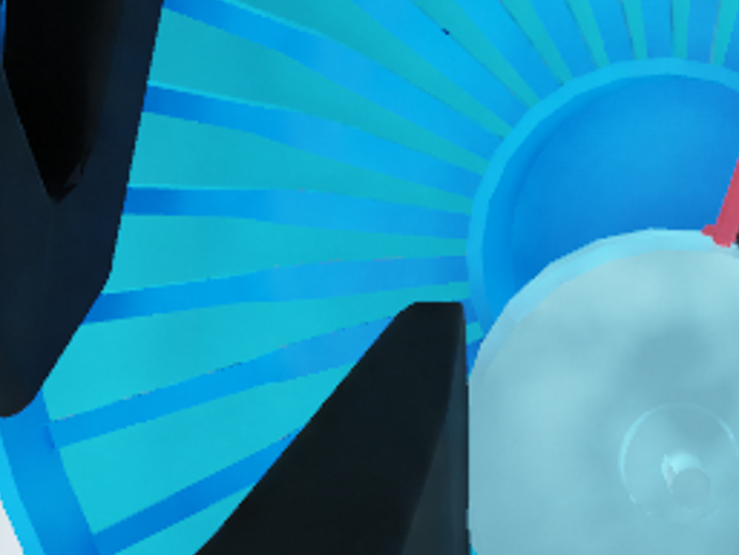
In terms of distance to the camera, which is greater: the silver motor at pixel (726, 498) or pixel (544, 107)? Pixel (544, 107)
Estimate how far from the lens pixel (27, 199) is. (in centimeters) ~12.5 cm
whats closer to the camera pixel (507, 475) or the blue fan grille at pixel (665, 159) Pixel (507, 475)
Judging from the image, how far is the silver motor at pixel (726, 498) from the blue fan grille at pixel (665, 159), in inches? ~2.1 in
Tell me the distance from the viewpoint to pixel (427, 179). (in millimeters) ~165 mm
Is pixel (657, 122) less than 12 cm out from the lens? No
